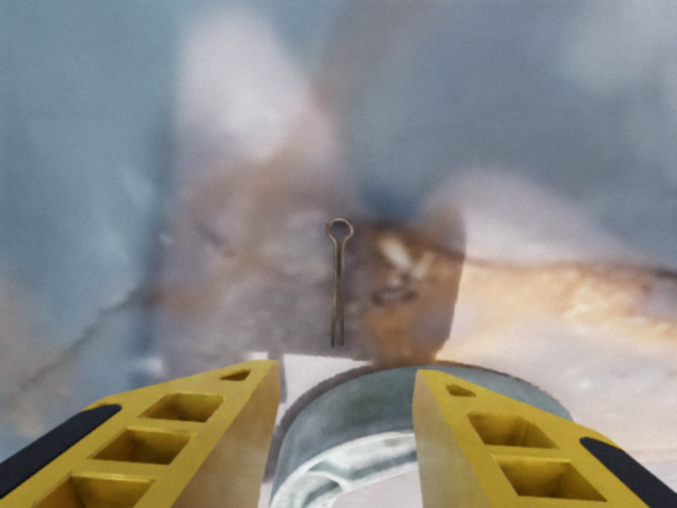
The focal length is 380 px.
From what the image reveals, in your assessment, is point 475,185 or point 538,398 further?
point 538,398

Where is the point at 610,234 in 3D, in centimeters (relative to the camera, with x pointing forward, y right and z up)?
(10.6, 7.6, 0.5)

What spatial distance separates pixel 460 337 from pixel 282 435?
8.2 centimetres

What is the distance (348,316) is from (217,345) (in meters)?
0.05

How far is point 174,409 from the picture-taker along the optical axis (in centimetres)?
7.1

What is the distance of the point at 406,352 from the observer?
0.423 ft

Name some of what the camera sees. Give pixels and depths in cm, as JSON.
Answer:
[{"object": "thin metal pin", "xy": [341, 295], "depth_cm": 11.8}]

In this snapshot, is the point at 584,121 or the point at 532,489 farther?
the point at 584,121

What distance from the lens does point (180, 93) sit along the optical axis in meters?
0.10

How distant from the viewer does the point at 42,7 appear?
90mm

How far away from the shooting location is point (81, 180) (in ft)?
0.36

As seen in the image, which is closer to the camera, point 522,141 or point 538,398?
point 522,141

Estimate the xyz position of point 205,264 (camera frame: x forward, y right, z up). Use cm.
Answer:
(11.9, -4.2, -0.3)

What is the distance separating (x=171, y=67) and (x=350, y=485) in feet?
0.46

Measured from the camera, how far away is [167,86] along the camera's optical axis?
3.78 inches

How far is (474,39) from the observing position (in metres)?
0.09

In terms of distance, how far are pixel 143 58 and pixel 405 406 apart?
0.12m

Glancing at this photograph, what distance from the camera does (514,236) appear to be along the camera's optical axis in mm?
108
